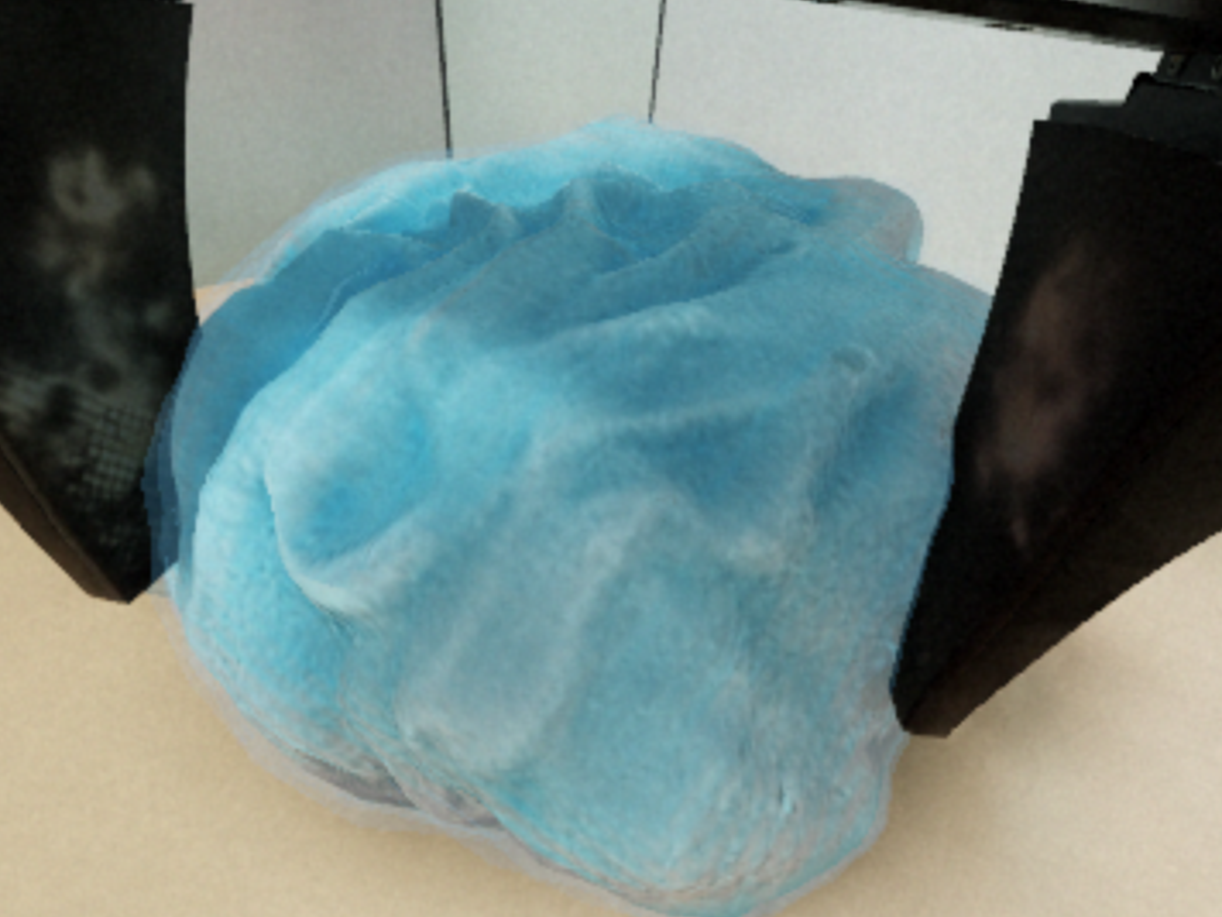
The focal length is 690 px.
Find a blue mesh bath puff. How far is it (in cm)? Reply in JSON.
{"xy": [506, 537], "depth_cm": 6.8}
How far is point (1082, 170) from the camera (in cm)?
6.8
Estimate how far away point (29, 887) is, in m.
0.104
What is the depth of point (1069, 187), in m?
0.070
